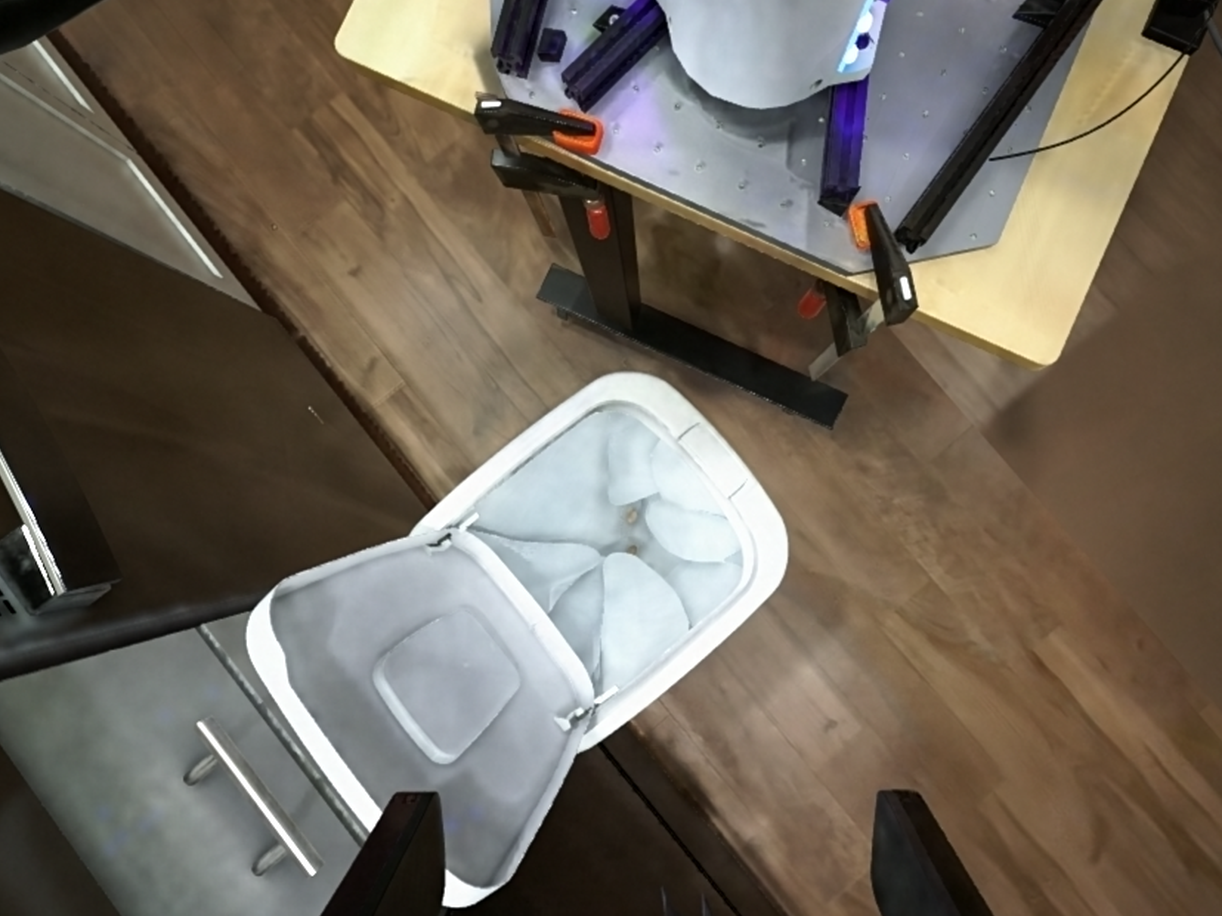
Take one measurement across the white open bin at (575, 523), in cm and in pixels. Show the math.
Physical span ≈ 44.7 cm
Opposite edges: (329, 779), (746, 467)
Span in pixels = √((746 − 329)² + (779 − 467)²) = 521 px
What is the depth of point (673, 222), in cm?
122.2
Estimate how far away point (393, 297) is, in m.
1.207
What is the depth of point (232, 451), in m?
0.666
